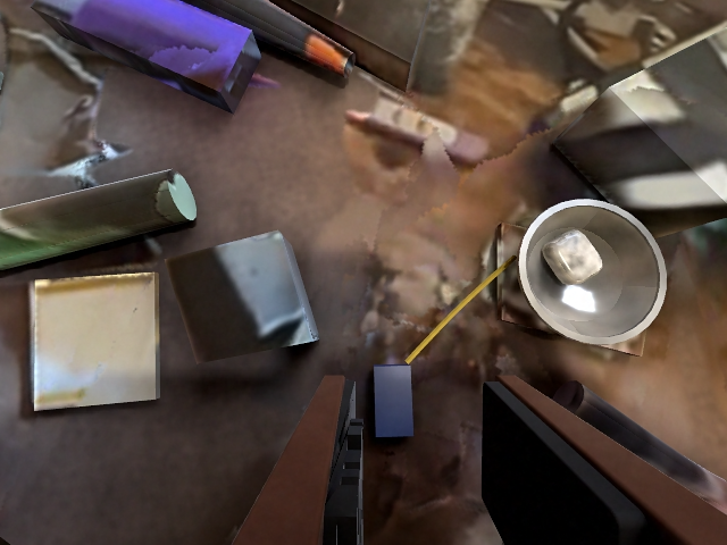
**From this vantage point, how far off is the purple rectangular block at (210, 65) in cm? Answer in a sentence.**
Looking through the camera, the purple rectangular block at (210, 65) is about 9.5 cm away.

**Along the viewing direction, how far away is the small blue block at (389, 419) in cm? Answer in a sentence.**
The small blue block at (389, 419) appears at a camera distance of 8.5 cm.

**Length of the straight line joining the small blue block at (389, 419) and the round lamp reflector at (590, 257) in cm? Answer in a sentence.**
Between the small blue block at (389, 419) and the round lamp reflector at (590, 257), the distance is 6.9 cm.

**From where this photo was taken, how far away is the round lamp reflector at (590, 257) in cm? Answer in a sentence.**
From the look of it, the round lamp reflector at (590, 257) is 8.5 cm from the camera.

**Tell me the distance from the viewpoint to the spot at (224, 328). (Unit: cm) Answer in a sentence.**
The z-distance from the camera to the spot at (224, 328) is 7.7 cm.

**Tell me the distance from the camera to the flat cream square at (94, 353). (Unit: cm) Answer in a sentence.**
Looking through the camera, the flat cream square at (94, 353) is about 8.9 cm away.

**Checking: how far is the spot at (267, 135) from my camera right now in cm? Answer in a sentence.**
The distance between the camera and the spot at (267, 135) comes out to 10.3 cm.

